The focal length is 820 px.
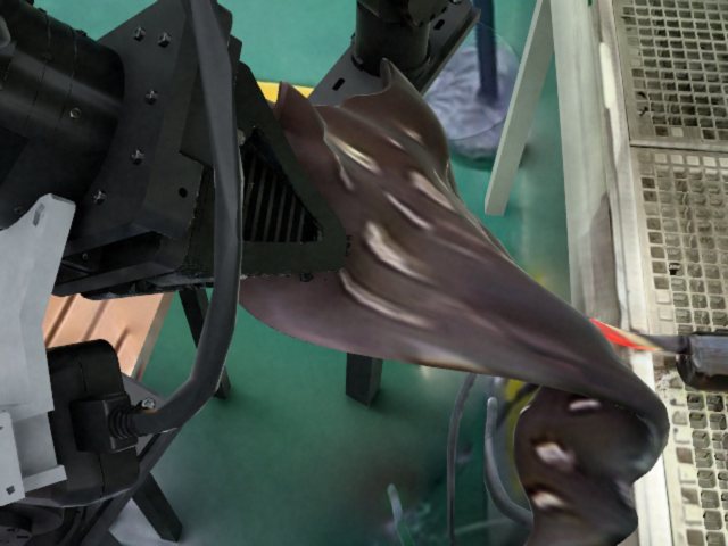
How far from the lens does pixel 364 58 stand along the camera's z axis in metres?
0.696

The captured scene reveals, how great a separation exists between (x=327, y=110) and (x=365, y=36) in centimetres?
37.5

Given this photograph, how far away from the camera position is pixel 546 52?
1.201 meters

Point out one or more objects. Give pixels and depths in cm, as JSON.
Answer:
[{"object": "grey cable", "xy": [455, 414], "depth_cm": 70.3}]

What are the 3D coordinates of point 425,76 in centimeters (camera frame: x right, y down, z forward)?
(5.4, -17.2, 72.0)

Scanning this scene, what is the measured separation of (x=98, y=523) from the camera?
513mm

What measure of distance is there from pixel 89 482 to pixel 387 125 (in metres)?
0.195

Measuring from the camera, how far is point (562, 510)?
354 millimetres

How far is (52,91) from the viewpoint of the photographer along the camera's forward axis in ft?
0.645

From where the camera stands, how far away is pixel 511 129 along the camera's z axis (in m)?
1.346

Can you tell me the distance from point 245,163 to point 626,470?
194mm

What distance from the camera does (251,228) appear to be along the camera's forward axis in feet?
0.826

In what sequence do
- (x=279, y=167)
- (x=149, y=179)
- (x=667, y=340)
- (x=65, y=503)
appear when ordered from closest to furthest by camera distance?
(x=149, y=179)
(x=65, y=503)
(x=279, y=167)
(x=667, y=340)

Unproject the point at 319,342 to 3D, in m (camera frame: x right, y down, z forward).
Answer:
(-0.015, 0.024, 0.281)

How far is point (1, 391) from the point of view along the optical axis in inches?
7.97

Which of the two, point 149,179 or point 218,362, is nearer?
point 218,362

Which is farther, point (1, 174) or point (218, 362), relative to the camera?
point (1, 174)
